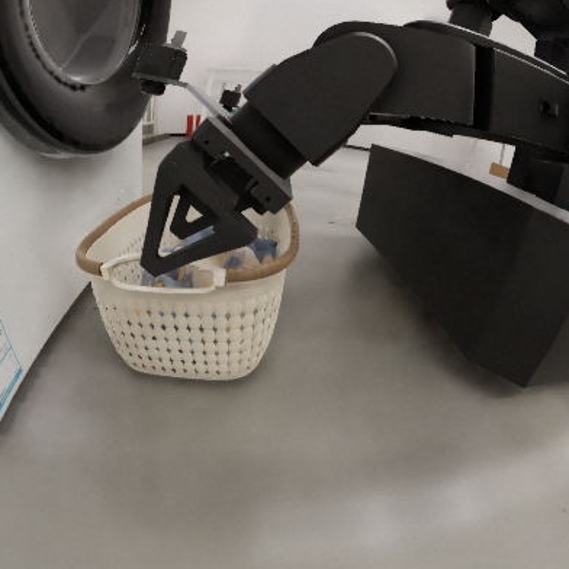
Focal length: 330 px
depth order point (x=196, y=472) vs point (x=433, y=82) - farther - point (x=196, y=472)
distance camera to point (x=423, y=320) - 515 millimeters
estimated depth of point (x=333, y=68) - 147 millimeters
